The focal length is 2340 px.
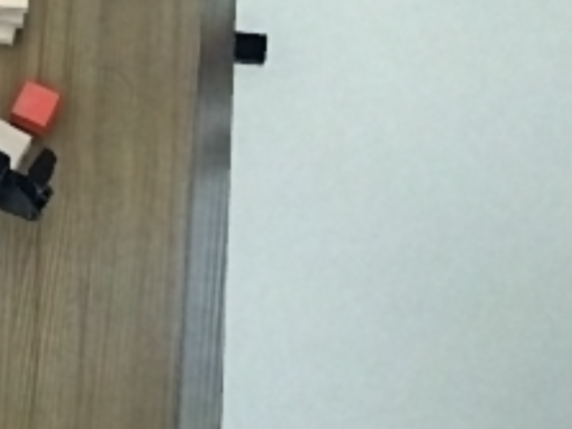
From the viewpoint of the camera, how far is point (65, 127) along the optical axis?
1773mm

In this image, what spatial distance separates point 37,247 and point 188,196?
121mm

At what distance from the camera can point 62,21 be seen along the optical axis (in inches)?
70.42

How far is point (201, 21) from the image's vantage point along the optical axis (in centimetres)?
180.2

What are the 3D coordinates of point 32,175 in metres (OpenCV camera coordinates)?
(-0.183, -0.028, 1.681)

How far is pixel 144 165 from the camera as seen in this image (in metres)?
1.776

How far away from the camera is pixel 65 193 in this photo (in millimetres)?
1764

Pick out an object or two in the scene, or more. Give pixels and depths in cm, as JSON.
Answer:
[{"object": "red cube", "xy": [24, 111], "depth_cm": 174.3}]

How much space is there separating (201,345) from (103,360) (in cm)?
7.4

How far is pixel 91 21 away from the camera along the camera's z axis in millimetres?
1792

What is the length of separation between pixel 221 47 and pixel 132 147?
105 mm

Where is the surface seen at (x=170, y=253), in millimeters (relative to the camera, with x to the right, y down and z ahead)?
(-87, 29, 1766)

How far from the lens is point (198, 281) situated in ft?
5.775

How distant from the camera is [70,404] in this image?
1.734 metres

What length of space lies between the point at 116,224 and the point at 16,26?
16.8cm
